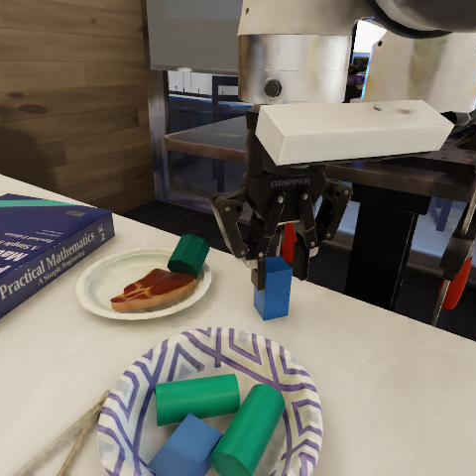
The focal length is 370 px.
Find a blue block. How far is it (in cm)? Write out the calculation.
Pixel: (268, 309)
Endpoints: (269, 320), (275, 256)
Apparent span = sqrt((275 - 269)^2 + (320 - 256)^2) = 64 px
Actual span ≈ 6.7 cm
Depth = focal length * actual span / apparent span = 370 * 6.7 / 64 = 38.7 cm
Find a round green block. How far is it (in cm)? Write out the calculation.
Pixel: (236, 441)
Endpoints: (231, 422), (267, 444)
Apparent span = sqrt((267 - 231)^2 + (444 - 422)^2) = 42 px
Actual span ≈ 2.8 cm
Depth = focal length * actual span / apparent span = 370 * 2.8 / 42 = 24.7 cm
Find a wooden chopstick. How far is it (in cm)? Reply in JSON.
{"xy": [44, 453], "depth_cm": 24.5}
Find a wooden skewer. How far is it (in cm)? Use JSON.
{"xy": [70, 455], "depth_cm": 24.6}
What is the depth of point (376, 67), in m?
0.502
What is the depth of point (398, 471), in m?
0.252
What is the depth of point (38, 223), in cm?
47.5
